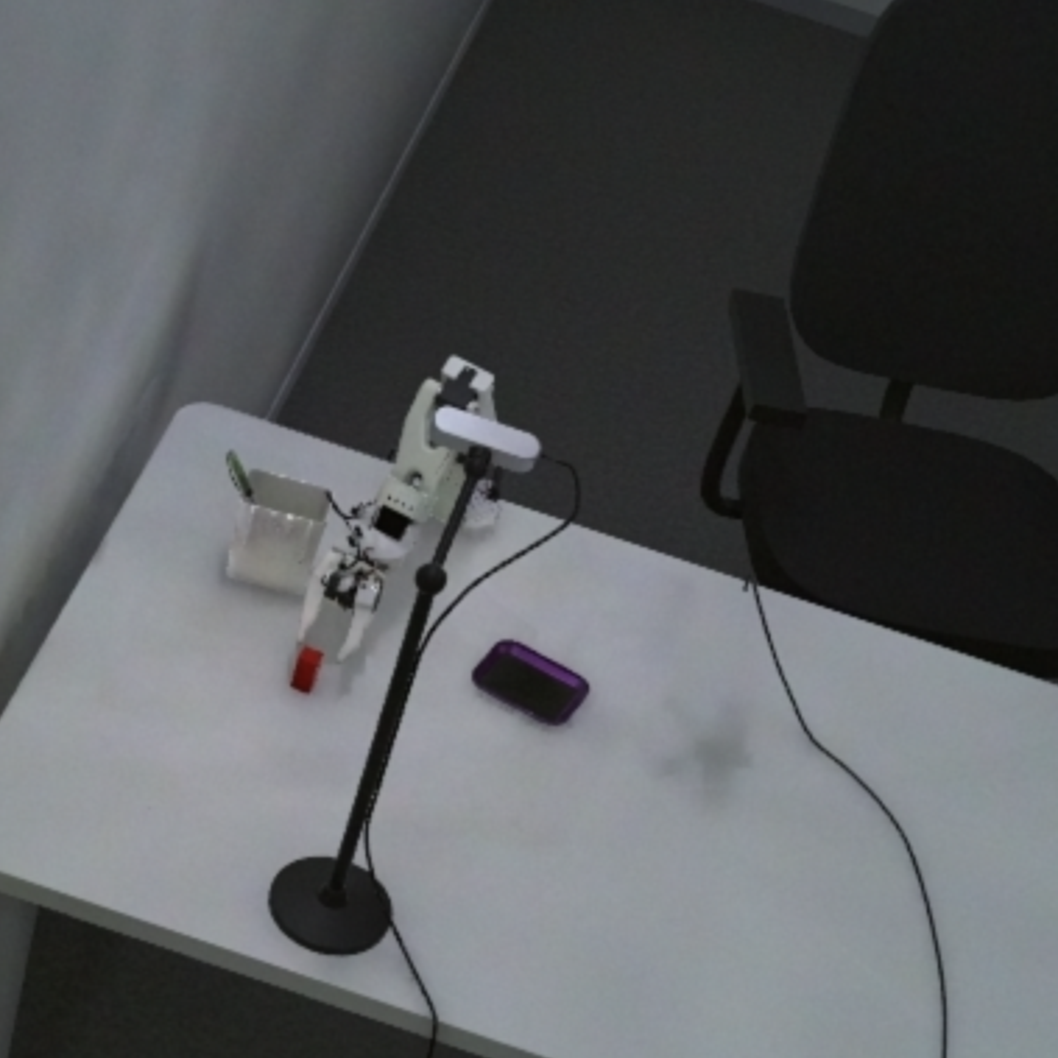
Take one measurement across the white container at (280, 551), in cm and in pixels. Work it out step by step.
Actual span ~ 11.1 cm
Edge pixels: (264, 585), (291, 477)
Span in the image = sqrt((291 - 264)**2 + (585 - 477)**2) = 111 px
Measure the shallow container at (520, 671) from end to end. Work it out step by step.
Actual span ~ 10.8 cm
Edge pixels: (483, 657), (577, 708)
Span in the image = sqrt((577 - 483)**2 + (708 - 657)**2) = 107 px
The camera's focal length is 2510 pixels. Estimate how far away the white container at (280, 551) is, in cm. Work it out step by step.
Depth = focal length * actual span / span in the image = 2510 * 11.1 / 111 = 251.0 cm
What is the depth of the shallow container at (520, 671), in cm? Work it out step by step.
Depth = focal length * actual span / span in the image = 2510 * 10.8 / 107 = 253.3 cm
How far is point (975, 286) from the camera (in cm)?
336.4
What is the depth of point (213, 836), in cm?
223.9
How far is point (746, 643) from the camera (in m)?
2.641
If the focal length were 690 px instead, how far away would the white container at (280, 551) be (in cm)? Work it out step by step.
Depth = focal length * actual span / span in the image = 690 * 11.1 / 111 = 69.0 cm
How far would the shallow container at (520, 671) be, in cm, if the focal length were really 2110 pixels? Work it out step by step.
Depth = focal length * actual span / span in the image = 2110 * 10.8 / 107 = 213.0 cm
